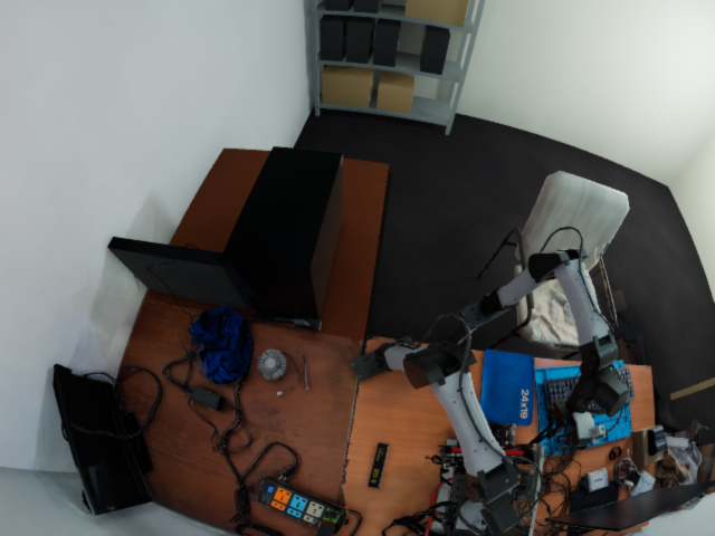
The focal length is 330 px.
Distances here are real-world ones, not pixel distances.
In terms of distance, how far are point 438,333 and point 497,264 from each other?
2.184 ft

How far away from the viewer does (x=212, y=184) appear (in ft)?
4.179

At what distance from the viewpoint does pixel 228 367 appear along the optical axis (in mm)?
852

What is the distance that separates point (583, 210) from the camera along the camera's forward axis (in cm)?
120.8

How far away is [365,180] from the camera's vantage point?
130.7cm

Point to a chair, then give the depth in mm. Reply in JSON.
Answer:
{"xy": [604, 203], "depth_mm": 1160}

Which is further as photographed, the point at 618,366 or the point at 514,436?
the point at 618,366

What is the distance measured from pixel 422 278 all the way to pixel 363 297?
97.9cm

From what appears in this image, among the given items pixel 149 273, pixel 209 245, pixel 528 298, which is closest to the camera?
pixel 149 273

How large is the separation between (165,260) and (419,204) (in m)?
1.803

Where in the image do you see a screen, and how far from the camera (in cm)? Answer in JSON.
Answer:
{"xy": [209, 275], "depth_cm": 81.0}

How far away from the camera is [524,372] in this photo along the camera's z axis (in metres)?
0.928

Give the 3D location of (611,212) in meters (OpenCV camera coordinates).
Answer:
(1.187, -0.258, 1.179)

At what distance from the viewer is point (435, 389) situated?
0.501 metres

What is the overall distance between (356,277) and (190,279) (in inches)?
20.89

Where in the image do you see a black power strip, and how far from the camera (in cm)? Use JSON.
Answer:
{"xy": [306, 511], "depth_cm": 67.8}

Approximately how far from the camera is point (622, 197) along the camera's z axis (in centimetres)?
113.7

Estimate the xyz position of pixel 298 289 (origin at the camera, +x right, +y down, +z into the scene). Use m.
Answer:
(-0.150, 0.056, 0.821)

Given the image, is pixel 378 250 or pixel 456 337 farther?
pixel 456 337

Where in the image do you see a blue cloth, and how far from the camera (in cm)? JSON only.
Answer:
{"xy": [218, 351], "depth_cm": 88.4}

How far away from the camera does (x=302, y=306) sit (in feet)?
3.008

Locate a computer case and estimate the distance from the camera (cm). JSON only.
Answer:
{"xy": [292, 250], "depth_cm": 73.7}

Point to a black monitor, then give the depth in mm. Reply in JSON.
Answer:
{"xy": [106, 467], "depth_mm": 544}
